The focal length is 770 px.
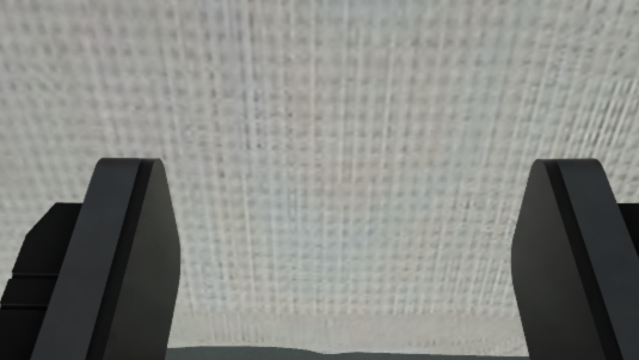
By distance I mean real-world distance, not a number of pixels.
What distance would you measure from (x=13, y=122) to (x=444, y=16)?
0.237 metres

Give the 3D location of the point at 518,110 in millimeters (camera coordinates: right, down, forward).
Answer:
(107, -37, 412)

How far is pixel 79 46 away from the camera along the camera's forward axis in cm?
38.6

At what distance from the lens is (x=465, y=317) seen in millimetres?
541

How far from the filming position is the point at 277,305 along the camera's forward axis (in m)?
0.532

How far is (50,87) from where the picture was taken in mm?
404

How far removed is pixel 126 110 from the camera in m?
0.414

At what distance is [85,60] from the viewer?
39.2 centimetres

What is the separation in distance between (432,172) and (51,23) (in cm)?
22.0

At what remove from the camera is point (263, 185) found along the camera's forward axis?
0.452 meters

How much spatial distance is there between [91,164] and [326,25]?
16.3 cm

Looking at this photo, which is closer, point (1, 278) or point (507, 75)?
point (507, 75)

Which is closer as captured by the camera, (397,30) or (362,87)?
(397,30)

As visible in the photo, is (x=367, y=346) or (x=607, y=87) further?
(x=367, y=346)

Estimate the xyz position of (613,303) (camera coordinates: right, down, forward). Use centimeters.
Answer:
(2.9, 1.2, 7.4)

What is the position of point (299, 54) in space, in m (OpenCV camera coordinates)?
(-0.010, -0.063, 0.388)

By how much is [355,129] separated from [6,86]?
0.185m

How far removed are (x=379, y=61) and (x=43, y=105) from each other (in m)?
0.180

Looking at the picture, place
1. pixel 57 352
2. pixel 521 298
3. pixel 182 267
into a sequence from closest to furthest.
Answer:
pixel 57 352
pixel 521 298
pixel 182 267

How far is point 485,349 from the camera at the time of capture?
1.864 ft

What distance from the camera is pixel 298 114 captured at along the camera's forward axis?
41.5 cm

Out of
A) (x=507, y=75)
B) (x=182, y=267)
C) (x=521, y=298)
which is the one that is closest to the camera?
(x=521, y=298)

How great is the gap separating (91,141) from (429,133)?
0.616 feet
